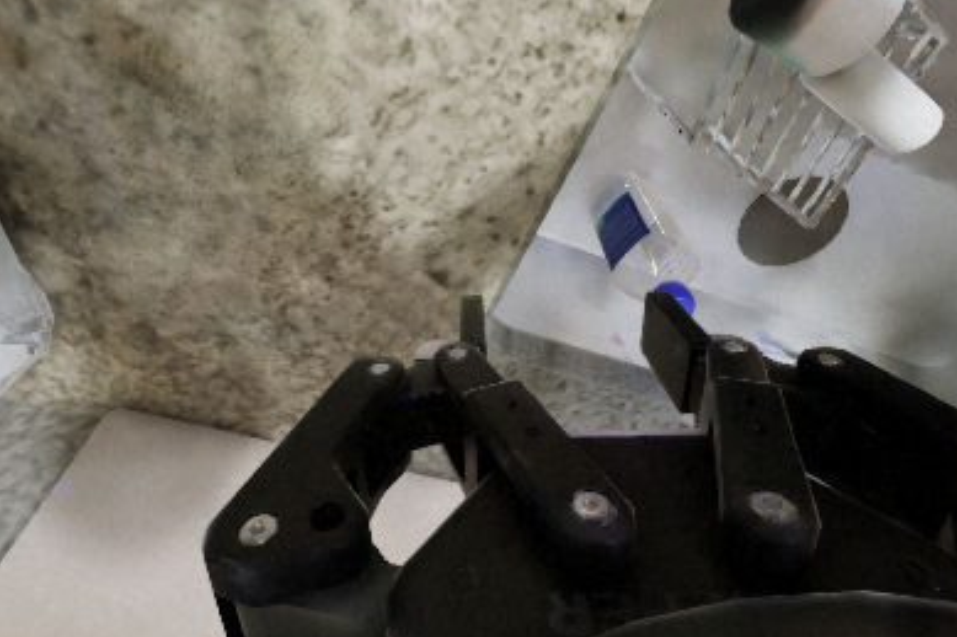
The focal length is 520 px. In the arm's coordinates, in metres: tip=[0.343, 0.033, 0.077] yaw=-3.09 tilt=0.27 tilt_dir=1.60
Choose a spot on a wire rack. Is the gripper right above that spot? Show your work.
Wire rack: at (758, 180)
Where the gripper would land: (527, 156)
Offset right in the picture ≈ 0.148 m
Offset up in the picture ≈ -0.035 m
Picture right, in the arm's axes = (cos(yaw), sin(yaw)) = (cos(-3.09), sin(-3.09)) = (-0.999, -0.052)
Picture up, in the arm's axes = (-sin(yaw), cos(yaw)) = (0.052, -0.999)
Move = offset right × picture right + offset up × picture up = 0.148 × (-0.999, -0.052) + (-0.035) × (0.052, -0.999) = (-0.150, 0.027) m
Target = tip + move = (0.343, 0.033) + (-0.150, 0.027) = (0.193, 0.060) m
Length of the move = √((-0.150)² + 0.027²) = 0.152 m
Lined up (within 0.02 m)? 0.152 ≥ 0.02, so no
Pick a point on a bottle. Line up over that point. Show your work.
Bottle: at (623, 210)
Where the gripper would land: (527, 156)
Offset right in the picture ≈ 0.103 m
Offset up in the picture ≈ -0.115 m
Picture right, in the arm's axes = (cos(yaw), sin(yaw)) = (cos(-3.09), sin(-3.09)) = (-0.999, -0.052)
Picture up, in the arm's axes = (-sin(yaw), cos(yaw)) = (0.052, -0.999)
Move = offset right × picture right + offset up × picture up = 0.103 × (-0.999, -0.052) + (-0.115) × (0.052, -0.999) = (-0.109, 0.110) m
Target = tip + move = (0.343, 0.033) + (-0.109, 0.110) = (0.234, 0.143) m
Length of the move = √((-0.109)² + 0.110²) = 0.155 m
Lined up already (within 0.02 m)? 0.155 ≥ 0.02, so no
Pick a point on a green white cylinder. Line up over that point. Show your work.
Green white cylinder: at (842, 3)
Where the gripper would land: (527, 156)
Offset right in the picture ≈ 0.128 m
Offset up in the picture ≈ 0.072 m
Picture right, in the arm's axes = (cos(yaw), sin(yaw)) = (cos(-3.09), sin(-3.09)) = (-0.999, -0.052)
Picture up, in the arm's axes = (-sin(yaw), cos(yaw)) = (0.052, -0.999)
Move = offset right × picture right + offset up × picture up = 0.128 × (-0.999, -0.052) + 0.072 × (0.052, -0.999) = (-0.124, -0.079) m
Target = tip + move = (0.343, 0.033) + (-0.124, -0.079) = (0.219, -0.046) m
Length of the move = √((-0.124)² + (-0.079)²) = 0.147 m
Lined up already (within 0.02 m)? 0.147 ≥ 0.02, so no
